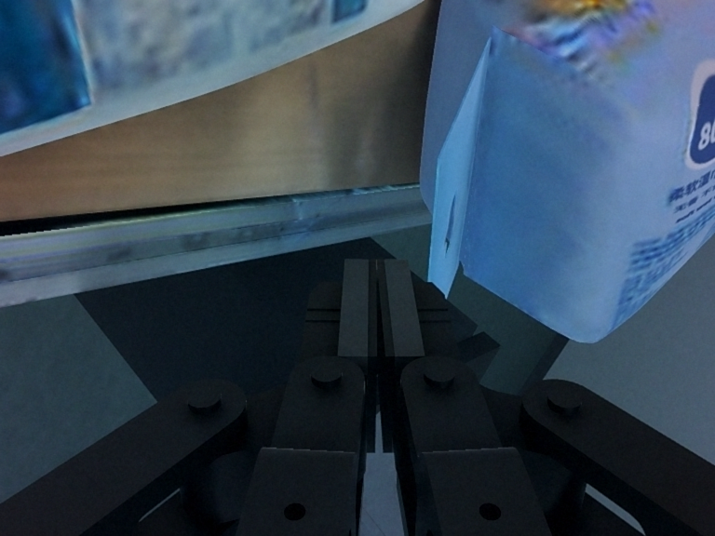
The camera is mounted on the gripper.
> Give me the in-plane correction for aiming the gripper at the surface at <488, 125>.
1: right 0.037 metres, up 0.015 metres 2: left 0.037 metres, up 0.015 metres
1
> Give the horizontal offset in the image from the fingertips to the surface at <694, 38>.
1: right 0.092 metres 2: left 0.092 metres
1
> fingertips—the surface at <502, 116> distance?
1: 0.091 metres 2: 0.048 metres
1
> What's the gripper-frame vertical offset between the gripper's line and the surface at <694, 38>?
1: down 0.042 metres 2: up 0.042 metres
2
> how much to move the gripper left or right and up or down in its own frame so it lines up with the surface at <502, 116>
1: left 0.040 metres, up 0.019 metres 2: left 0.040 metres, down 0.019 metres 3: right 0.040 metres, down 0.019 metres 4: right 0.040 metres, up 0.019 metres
4
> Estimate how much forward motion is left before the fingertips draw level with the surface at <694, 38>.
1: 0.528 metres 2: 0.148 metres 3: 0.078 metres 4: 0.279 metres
3
